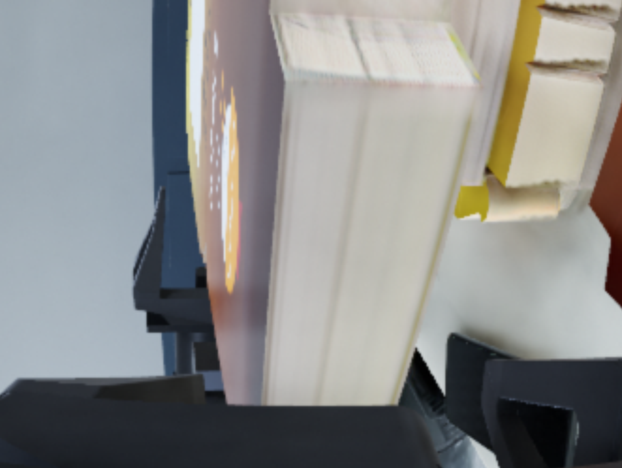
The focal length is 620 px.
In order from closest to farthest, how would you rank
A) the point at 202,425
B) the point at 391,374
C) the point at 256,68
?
1. the point at 202,425
2. the point at 256,68
3. the point at 391,374

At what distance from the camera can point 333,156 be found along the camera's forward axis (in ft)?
0.428

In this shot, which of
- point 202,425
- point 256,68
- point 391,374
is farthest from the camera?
point 391,374

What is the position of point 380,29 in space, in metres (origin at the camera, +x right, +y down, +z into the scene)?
(0.016, -0.047, 0.135)

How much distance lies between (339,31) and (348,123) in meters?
0.022

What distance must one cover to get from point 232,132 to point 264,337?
0.253ft

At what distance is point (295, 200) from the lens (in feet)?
0.441

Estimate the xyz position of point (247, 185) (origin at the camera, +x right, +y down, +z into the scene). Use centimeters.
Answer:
(-1.8, -1.4, 17.5)

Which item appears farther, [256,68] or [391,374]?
[391,374]

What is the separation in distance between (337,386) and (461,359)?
0.324 meters

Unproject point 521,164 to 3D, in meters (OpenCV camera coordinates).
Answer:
(0.098, -0.032, 0.275)

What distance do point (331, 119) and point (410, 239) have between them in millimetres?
40

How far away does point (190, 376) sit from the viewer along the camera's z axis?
150 millimetres

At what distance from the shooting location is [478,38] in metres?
0.259

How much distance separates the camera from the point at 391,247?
0.489ft

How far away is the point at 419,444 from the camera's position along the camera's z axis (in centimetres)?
7.9

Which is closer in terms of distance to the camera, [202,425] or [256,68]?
[202,425]

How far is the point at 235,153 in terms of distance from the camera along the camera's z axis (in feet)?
0.646

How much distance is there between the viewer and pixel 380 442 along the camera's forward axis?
0.079m

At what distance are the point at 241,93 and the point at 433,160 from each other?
68 mm

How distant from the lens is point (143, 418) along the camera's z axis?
0.087 metres
